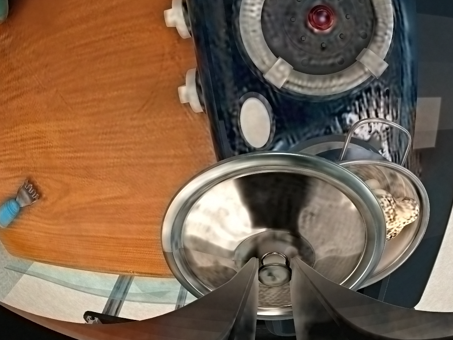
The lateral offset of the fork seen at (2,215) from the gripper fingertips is 32.3 cm to the left.
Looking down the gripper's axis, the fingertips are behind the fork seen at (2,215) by 7.6 cm.
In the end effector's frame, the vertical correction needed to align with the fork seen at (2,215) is 8.2 cm down.
